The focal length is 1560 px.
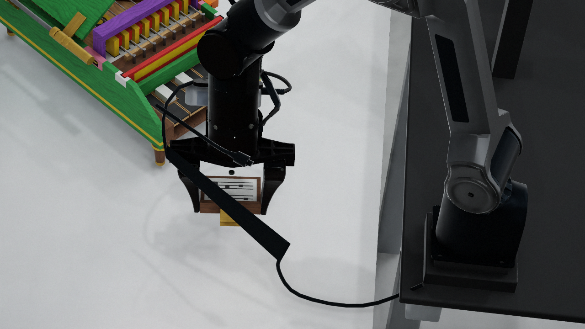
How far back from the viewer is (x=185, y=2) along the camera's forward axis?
2.011 meters

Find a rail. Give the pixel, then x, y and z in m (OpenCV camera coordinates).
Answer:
(123,20), at (-0.210, -0.179, 1.939)

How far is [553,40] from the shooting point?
6.860 feet

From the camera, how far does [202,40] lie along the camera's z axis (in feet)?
5.549

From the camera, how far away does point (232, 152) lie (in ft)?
5.481

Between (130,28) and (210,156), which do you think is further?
(130,28)

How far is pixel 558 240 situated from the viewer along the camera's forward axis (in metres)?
1.845

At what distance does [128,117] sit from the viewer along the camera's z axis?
1.953m

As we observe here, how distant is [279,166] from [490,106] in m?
0.290

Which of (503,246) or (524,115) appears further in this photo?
(524,115)

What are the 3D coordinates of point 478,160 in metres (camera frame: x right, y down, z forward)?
(0.195, -0.004, 1.634)

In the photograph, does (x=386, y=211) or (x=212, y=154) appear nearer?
(x=212, y=154)

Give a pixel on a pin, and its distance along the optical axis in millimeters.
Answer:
(75,51), 1925 millimeters

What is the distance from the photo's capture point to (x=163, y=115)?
1785 mm

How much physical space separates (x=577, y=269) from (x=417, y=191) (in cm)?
21.3

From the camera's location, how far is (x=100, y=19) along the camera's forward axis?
2007 millimetres

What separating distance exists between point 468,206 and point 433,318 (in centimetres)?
18.4

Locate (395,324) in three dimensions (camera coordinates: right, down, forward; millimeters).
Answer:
(135, 210, 2046)

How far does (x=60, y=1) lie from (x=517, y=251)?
2.163ft
